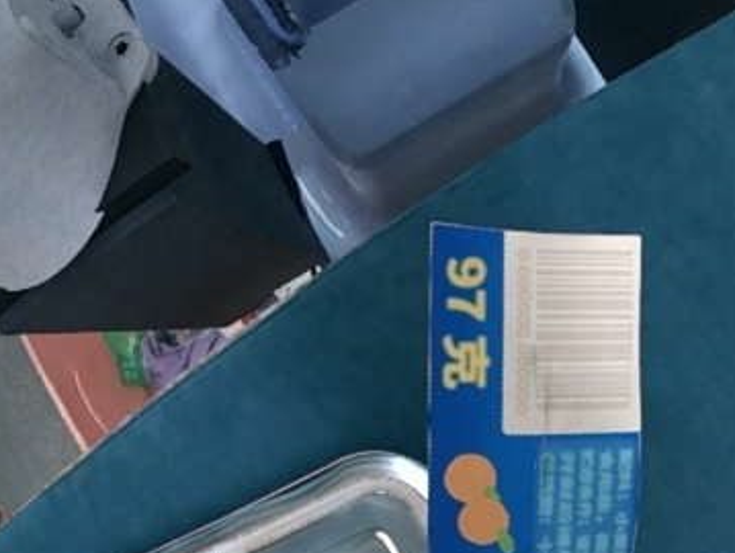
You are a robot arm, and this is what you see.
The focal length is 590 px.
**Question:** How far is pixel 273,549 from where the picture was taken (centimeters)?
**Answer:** About 26.1 cm

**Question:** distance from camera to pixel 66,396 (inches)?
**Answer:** About 29.1 in

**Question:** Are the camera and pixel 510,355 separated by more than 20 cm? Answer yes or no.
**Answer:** No

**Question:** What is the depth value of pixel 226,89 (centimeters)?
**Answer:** About 67.1 cm

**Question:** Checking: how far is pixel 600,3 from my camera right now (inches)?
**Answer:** About 19.8 in

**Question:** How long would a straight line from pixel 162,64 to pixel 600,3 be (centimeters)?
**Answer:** About 40.3 cm

